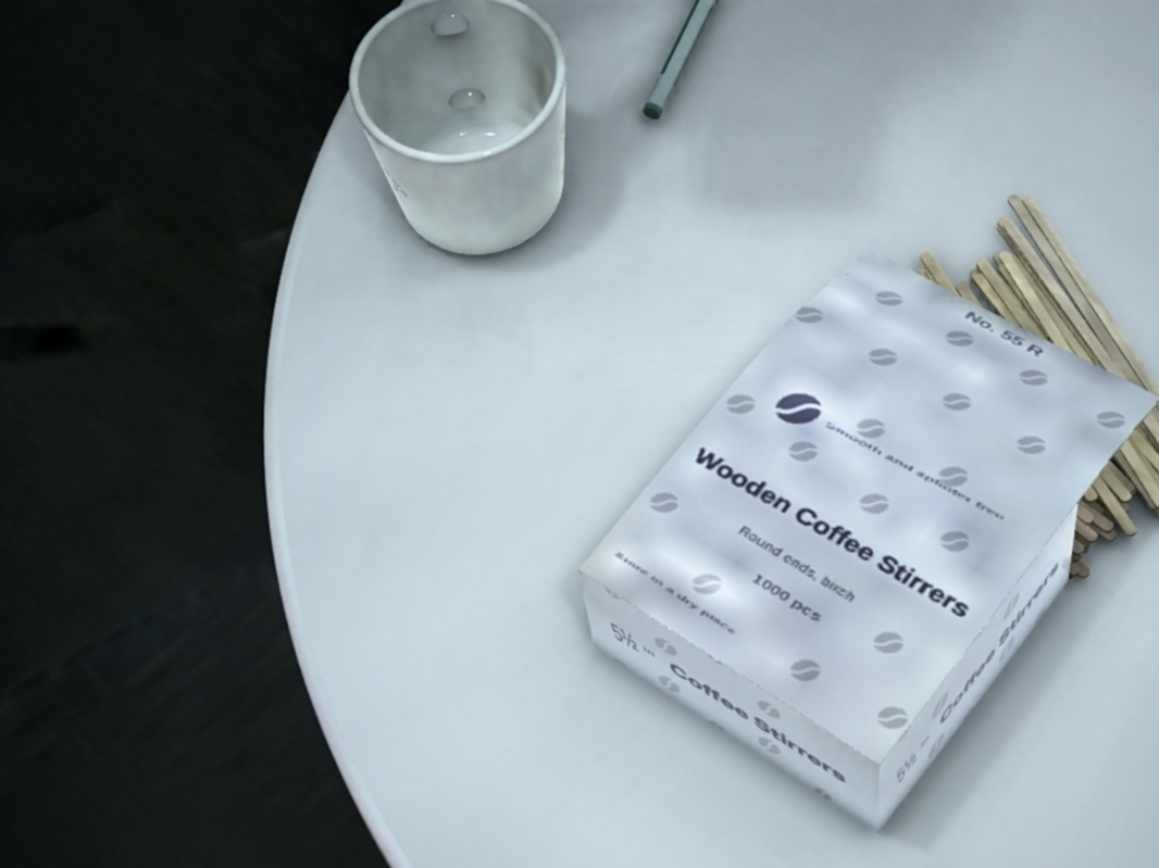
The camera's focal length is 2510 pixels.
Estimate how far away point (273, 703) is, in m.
1.861
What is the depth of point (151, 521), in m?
1.944
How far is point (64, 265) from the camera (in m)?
2.069
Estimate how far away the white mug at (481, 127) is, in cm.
109.3
